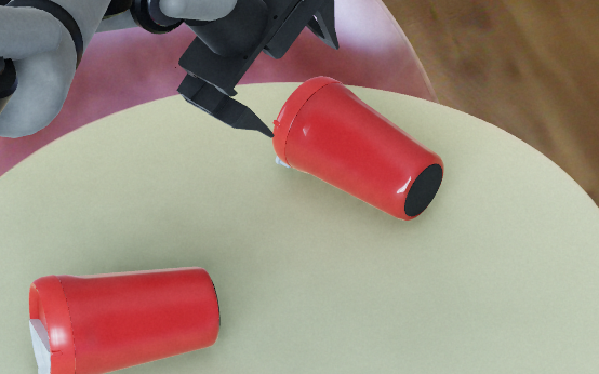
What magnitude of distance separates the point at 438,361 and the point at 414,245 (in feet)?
0.472

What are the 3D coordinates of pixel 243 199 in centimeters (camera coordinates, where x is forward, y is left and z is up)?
(171.8, 4.9, -1.1)

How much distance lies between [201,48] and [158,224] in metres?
0.206

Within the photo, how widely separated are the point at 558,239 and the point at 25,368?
0.464m

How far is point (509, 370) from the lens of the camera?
1537 mm

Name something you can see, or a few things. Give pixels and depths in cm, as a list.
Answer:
- red tumbler (331, 138): 167.3 cm

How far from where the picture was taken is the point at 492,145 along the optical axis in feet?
5.798

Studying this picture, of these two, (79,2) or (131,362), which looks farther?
(131,362)

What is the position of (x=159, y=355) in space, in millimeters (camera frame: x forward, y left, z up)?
(1526, 110, -132)

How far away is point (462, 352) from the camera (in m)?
1.555

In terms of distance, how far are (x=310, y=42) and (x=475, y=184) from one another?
1.211 ft

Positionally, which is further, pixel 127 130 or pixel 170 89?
pixel 170 89

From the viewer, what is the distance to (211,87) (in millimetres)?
1561

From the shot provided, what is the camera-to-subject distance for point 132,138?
70.65 inches

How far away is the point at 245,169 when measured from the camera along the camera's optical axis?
1.753 metres

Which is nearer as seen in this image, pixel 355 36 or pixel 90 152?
pixel 90 152

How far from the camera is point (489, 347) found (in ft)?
5.113

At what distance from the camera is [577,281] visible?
161.7cm
